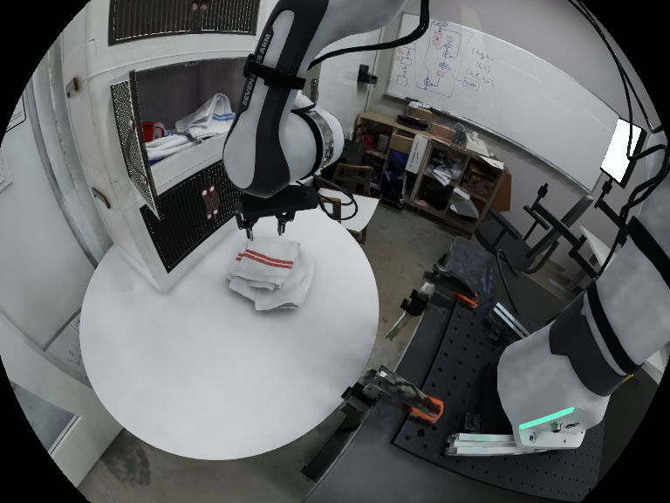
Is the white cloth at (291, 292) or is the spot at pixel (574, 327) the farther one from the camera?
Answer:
the white cloth at (291, 292)
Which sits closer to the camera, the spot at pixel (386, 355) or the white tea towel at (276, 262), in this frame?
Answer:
the white tea towel at (276, 262)
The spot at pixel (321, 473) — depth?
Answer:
around 760 mm
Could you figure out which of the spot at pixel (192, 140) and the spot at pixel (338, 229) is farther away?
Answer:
the spot at pixel (338, 229)
